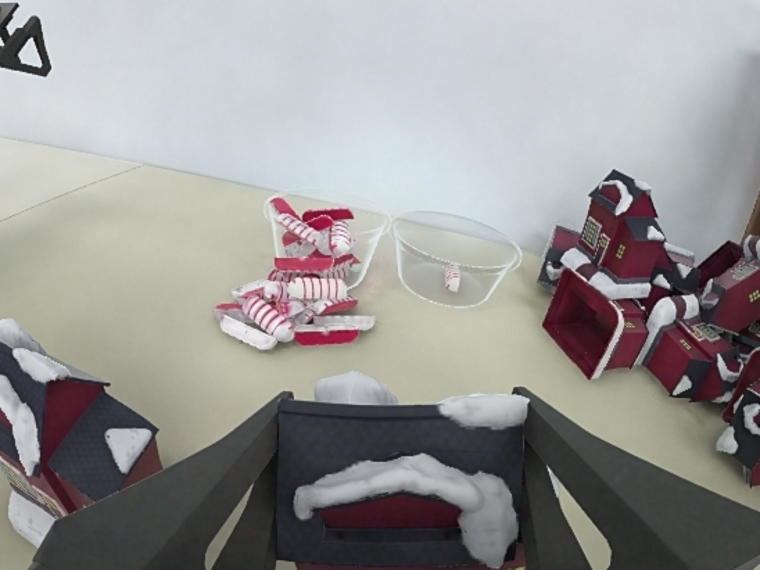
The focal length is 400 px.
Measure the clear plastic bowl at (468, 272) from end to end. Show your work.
Actual span ≈ 11.0 cm
Edge pixels: (396, 246), (504, 273)
Span in pixels = √((504 − 396)² + (273 − 246)²) = 111 px
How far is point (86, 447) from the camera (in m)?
0.115
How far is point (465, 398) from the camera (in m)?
0.090
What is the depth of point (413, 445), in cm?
8.8
